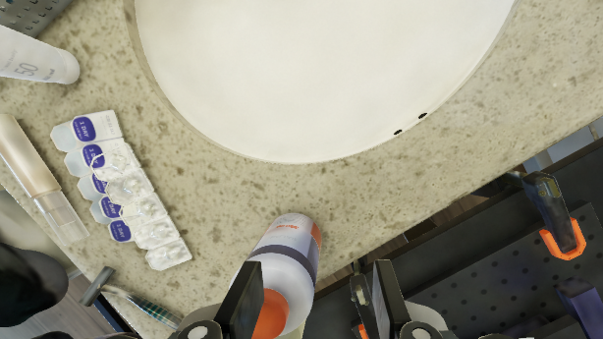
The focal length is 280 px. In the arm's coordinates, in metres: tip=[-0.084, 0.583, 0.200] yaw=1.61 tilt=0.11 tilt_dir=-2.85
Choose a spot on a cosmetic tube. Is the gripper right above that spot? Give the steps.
Cosmetic tube: pixel (1, 140)
Spot straight below the gripper: (332, 189)
Offset right in the image: about -0.339 m
Offset up in the image: about 0.057 m
Image right, in the arm's axes = (cos(yaw), sin(yaw)) = (cos(1.61), sin(1.61)) = (-0.039, 0.999)
Image up, in the arm's axes = (-sin(yaw), cos(yaw)) = (-0.999, -0.039)
Move = offset right * image right + offset up * image up = -0.339 * (-0.039, 0.999) + 0.057 * (-0.999, -0.039) = (-0.044, -0.341) m
Target = tip + move = (-0.084, 0.583) + (-0.044, -0.341) = (-0.128, 0.242) m
Length of the move = sqrt((-0.044)^2 + (-0.341)^2) = 0.344 m
Lined up (within 0.02 m)? 0.344 >= 0.02, so no
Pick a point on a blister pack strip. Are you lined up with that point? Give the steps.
Blister pack strip: pixel (158, 237)
Spot straight below the gripper: (332, 189)
Offset right in the image: about -0.203 m
Offset up in the image: about -0.054 m
Image right, in the arm's axes = (cos(yaw), sin(yaw)) = (cos(1.61), sin(1.61)) = (-0.039, 0.999)
Image up, in the arm's axes = (-sin(yaw), cos(yaw)) = (-0.999, -0.039)
Move = offset right * image right + offset up * image up = -0.203 * (-0.039, 0.999) + (-0.054) * (-0.999, -0.039) = (0.062, -0.201) m
Target = tip + move = (-0.084, 0.583) + (0.062, -0.201) = (-0.022, 0.382) m
Length of the move = sqrt(0.062^2 + (-0.201)^2) = 0.210 m
Lined up (within 0.02 m)? 0.210 >= 0.02, so no
